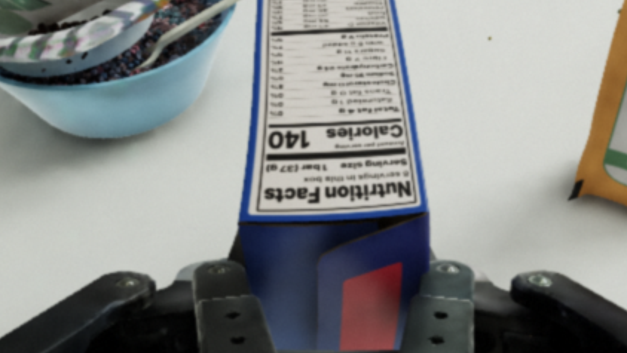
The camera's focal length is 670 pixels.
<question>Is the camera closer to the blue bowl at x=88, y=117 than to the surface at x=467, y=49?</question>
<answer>Yes</answer>
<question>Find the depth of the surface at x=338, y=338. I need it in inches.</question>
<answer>6.2 inches</answer>
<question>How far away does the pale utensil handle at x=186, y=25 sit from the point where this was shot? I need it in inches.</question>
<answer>16.4 inches</answer>
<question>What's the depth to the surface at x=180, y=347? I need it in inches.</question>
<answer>5.8 inches</answer>
